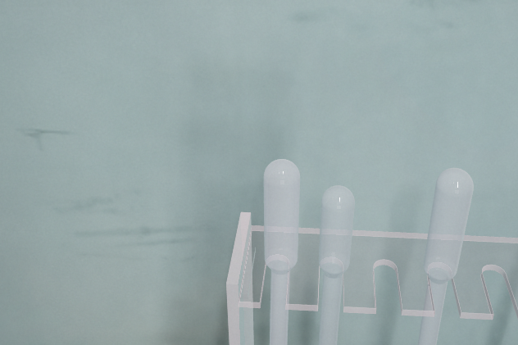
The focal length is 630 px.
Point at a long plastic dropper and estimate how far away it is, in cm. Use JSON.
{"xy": [277, 256], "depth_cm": 26.1}
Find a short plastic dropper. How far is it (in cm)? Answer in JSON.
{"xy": [337, 233], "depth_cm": 25.3}
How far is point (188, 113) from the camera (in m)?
0.28
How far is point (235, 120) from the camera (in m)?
0.29
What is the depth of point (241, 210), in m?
0.32
